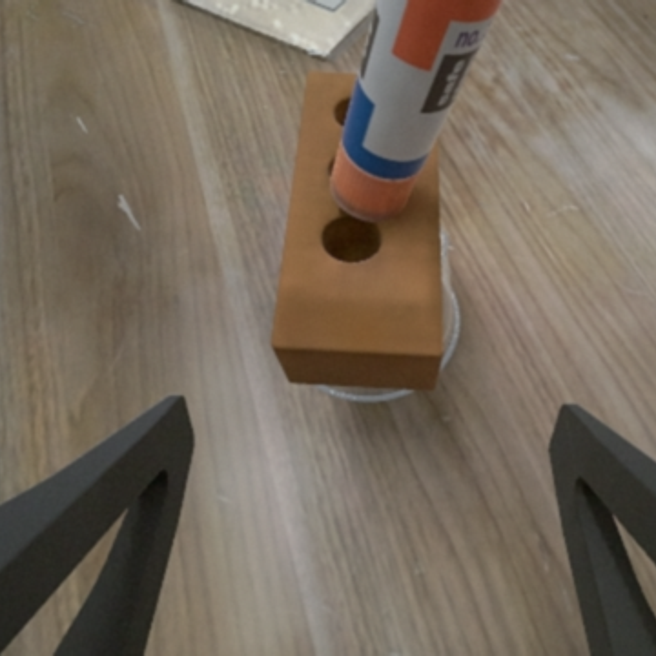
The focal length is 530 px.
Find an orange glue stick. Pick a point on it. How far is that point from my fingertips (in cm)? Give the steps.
Where the fingertips would meet: at (372, 421), depth ≈ 11.1 cm
Orange glue stick: at (420, 101), depth ≈ 12.7 cm
Forward = object depth - fingertip depth = 12.7 - 11.1 = 1.6 cm
Right of the fingertips ≈ 1.1 cm
Down from the fingertips ≈ -7.4 cm
Total distance = √(forward² + right² + down²) = √(1.6² + 1.1² + (-7.4)²) = 7.7 cm
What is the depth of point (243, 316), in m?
0.26
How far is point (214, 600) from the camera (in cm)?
20.0
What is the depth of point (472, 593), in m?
0.20
